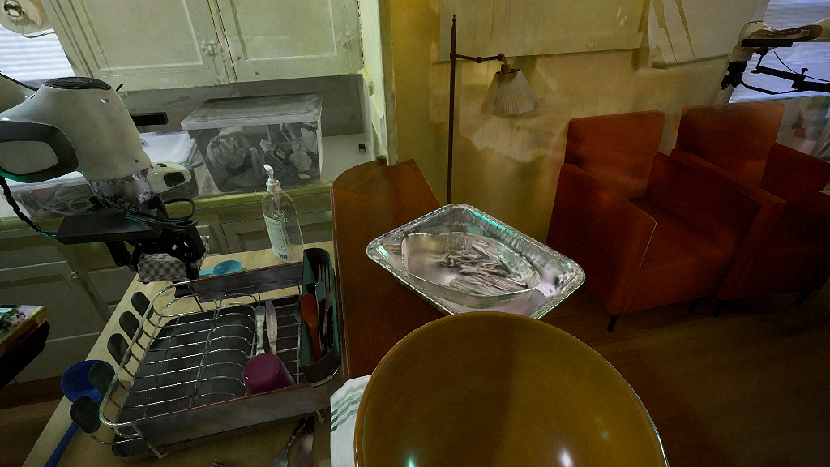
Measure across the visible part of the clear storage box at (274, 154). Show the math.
Real size ≈ 39.3 cm
Edges: (204, 162), (322, 150)
Size in the image = √((322 - 204)² + (162 - 150)²) = 119 px
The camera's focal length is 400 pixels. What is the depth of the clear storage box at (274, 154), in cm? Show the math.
Depth = focal length × real size / size in the image = 400 × 39.3 / 119 = 132.1 cm
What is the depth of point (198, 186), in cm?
139.1
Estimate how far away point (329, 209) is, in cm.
154.1
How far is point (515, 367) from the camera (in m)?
0.495
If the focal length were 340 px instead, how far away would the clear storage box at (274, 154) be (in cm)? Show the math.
Depth = focal length × real size / size in the image = 340 × 39.3 / 119 = 112.3 cm
